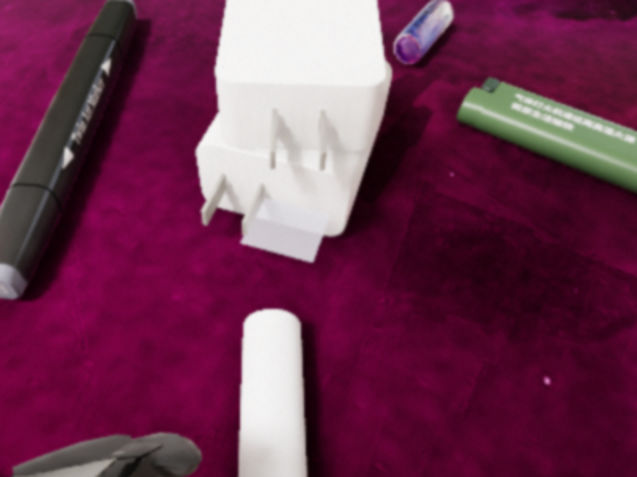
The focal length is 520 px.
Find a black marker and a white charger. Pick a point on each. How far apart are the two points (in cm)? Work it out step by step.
Black marker: pixel (101, 61), depth ≈ 19.5 cm
White charger: pixel (309, 36), depth ≈ 14.1 cm
Gap across the image ≈ 7.6 cm
Depth gap = 19.5 - 14.1 = 5.4 cm
Distance = √(gap across the image² + depth gap²) = √(7.6² + 5.4²) = 9.3 cm
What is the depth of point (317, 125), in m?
0.140
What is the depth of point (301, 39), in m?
0.140
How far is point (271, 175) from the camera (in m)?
0.152
